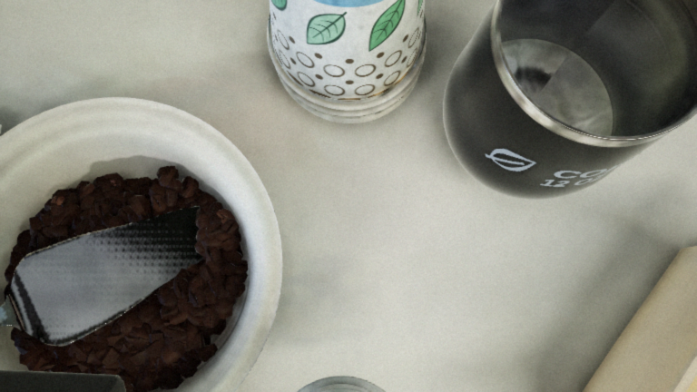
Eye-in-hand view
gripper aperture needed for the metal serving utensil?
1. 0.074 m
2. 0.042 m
2
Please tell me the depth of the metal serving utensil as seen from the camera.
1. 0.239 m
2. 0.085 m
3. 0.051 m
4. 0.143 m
1
